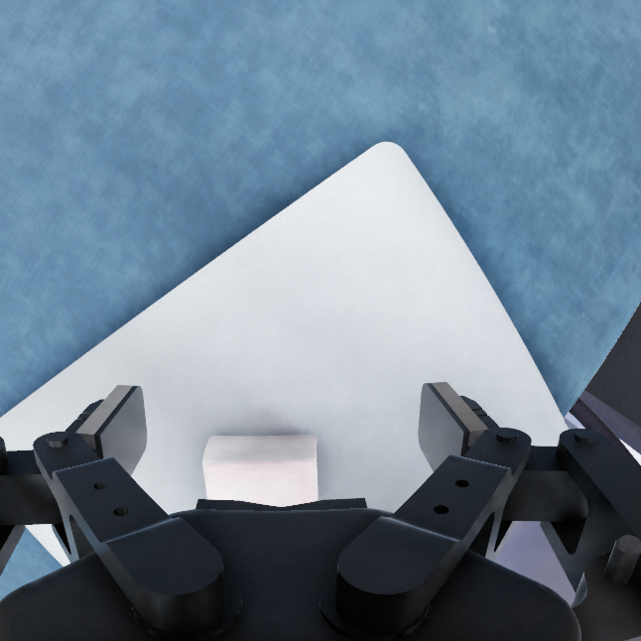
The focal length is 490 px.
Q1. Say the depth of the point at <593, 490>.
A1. 8.2 cm from the camera.

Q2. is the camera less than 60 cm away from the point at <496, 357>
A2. yes

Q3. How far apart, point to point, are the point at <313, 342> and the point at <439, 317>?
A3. Straight line: 6.1 cm.

